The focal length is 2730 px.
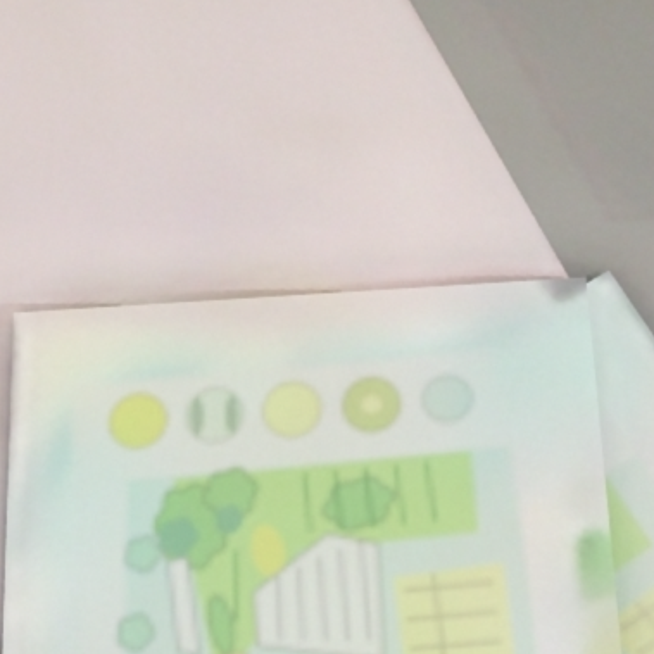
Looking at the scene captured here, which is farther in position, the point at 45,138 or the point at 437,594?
the point at 45,138

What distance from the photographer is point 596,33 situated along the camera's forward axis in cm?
35.5

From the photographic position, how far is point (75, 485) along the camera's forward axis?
315mm

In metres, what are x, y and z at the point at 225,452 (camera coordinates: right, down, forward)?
(-0.012, 0.015, 0.318)

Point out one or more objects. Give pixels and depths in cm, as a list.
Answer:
- pastel card (368,637): 30.7 cm

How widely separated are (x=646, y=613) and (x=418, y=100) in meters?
0.076

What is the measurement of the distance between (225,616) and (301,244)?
5.3 cm

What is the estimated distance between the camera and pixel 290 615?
30.8 cm

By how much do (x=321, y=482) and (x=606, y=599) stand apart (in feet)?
0.117

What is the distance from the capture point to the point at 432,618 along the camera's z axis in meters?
0.309

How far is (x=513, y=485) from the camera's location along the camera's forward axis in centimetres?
31.7

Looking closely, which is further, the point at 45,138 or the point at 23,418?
the point at 45,138

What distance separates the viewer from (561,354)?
0.326 m

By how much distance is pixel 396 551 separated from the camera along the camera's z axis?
313 millimetres

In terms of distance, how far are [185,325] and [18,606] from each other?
0.041 m

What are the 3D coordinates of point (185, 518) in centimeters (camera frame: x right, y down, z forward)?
(-1.6, 2.2, 31.4)

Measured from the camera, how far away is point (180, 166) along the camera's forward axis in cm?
34.3
